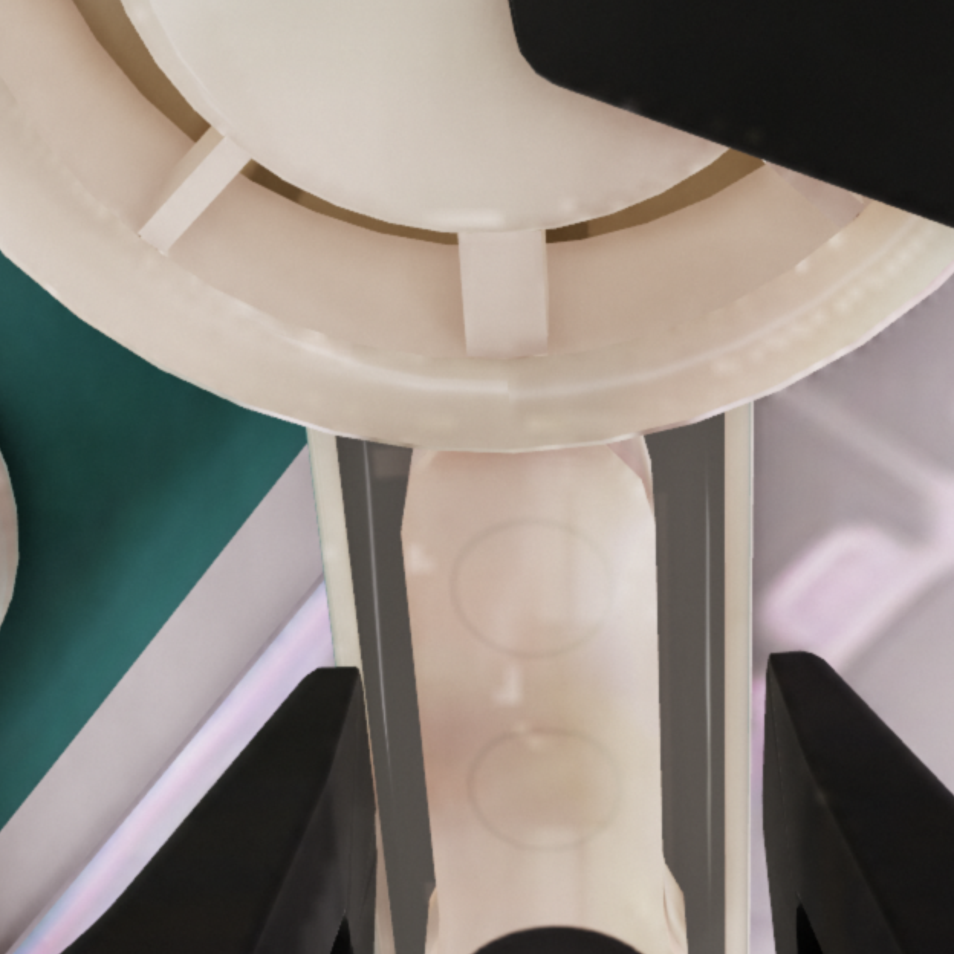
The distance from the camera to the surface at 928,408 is 15.7 centimeters.
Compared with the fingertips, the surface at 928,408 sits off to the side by 3.1 centimeters right.
